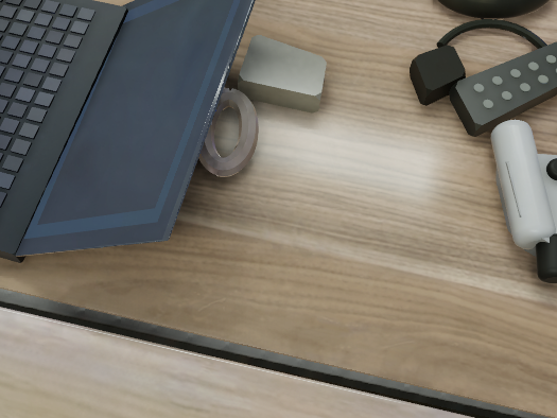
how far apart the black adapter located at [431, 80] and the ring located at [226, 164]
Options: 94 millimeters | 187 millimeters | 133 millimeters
187 millimeters
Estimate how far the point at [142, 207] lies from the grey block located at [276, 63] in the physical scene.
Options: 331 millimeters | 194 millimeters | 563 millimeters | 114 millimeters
194 millimeters
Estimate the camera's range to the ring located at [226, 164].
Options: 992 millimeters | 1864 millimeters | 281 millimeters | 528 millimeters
528 millimeters
